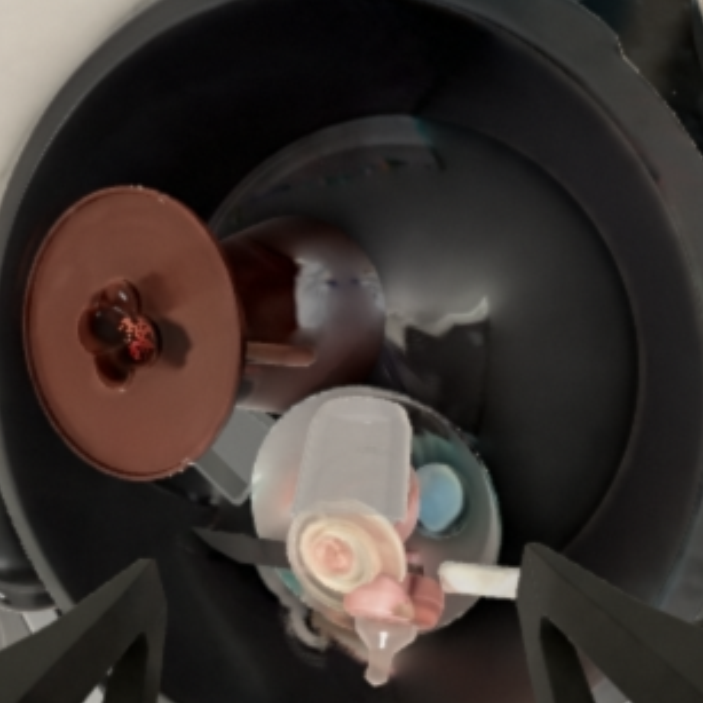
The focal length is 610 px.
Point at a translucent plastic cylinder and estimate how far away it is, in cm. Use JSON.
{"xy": [367, 468], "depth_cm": 30.9}
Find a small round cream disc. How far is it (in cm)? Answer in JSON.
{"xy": [321, 550], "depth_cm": 32.9}
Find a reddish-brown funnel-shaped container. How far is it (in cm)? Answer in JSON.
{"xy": [149, 395], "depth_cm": 26.1}
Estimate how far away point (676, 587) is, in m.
0.18
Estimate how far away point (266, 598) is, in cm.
39.4
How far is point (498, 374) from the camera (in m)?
0.34
